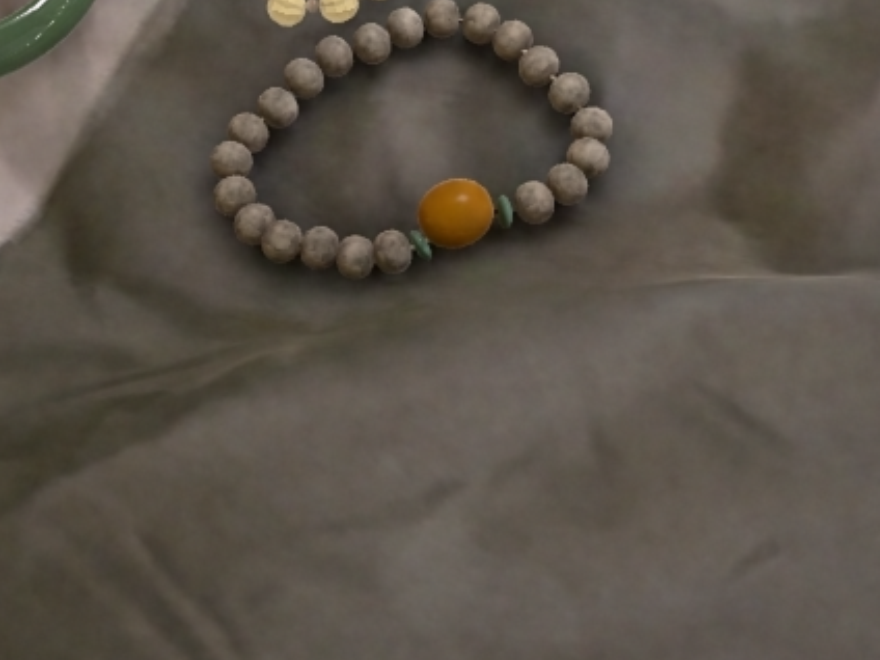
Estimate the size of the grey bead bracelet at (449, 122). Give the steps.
Actual size ≈ 7.5 cm
Endpoints: (216, 204), (583, 76)
Size in the image = √((583 − 216)² + (204 − 76)²) = 389 px
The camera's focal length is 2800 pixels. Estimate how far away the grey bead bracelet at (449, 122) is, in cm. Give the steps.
Distance from the camera = focal length × actual size / size in the image = 2800 × 7.5 / 389 = 54.0 cm
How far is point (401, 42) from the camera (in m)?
0.56
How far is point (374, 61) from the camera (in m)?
0.56
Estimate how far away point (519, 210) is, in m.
0.53
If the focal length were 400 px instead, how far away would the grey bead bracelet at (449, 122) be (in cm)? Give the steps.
Distance from the camera = focal length × actual size / size in the image = 400 × 7.5 / 389 = 7.7 cm
